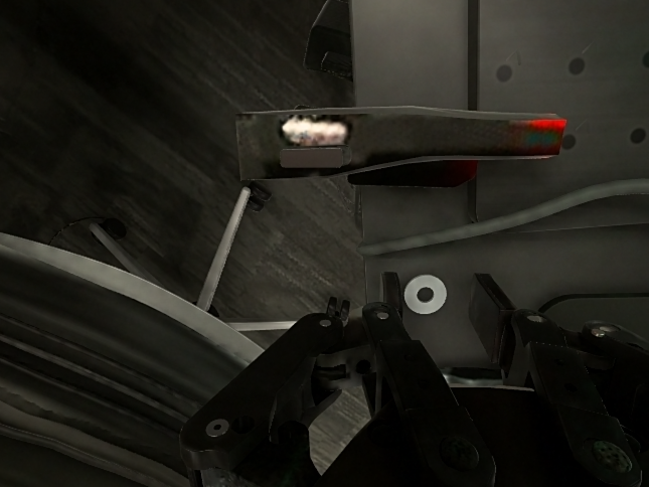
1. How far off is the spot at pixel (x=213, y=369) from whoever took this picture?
47.1 cm.
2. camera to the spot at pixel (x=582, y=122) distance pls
13.7 cm.
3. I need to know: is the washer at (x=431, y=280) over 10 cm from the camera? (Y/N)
Y.
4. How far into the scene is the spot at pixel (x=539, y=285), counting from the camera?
16.9 cm.
